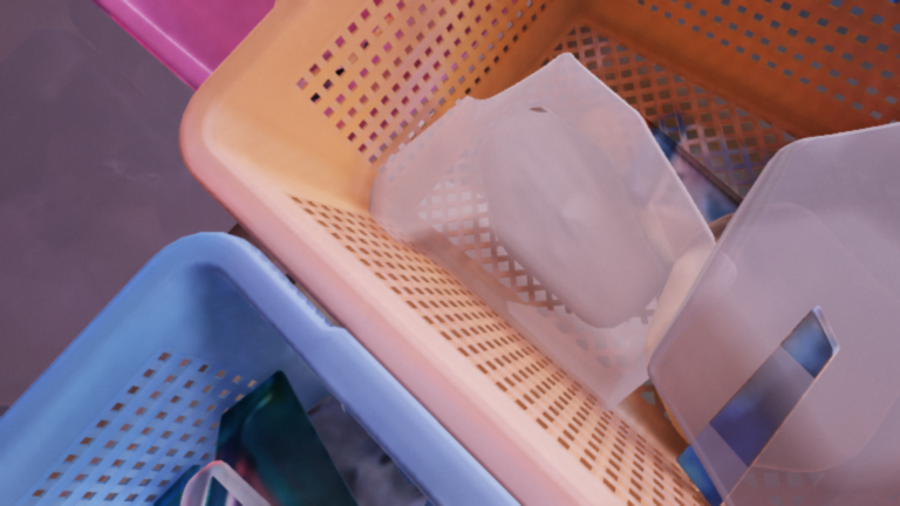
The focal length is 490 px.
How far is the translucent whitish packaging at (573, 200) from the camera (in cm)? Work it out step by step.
Actual size ~ 13.9 cm
Edges: (487, 306), (642, 116)
Size in the image = sqrt((642 - 487)**2 + (306 - 116)**2) = 245 px
Distance from the camera = focal length * actual size / size in the image = 490 * 13.9 / 245 = 27.8 cm
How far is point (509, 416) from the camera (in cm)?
15.8
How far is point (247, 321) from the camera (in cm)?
22.9
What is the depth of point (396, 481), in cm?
26.3
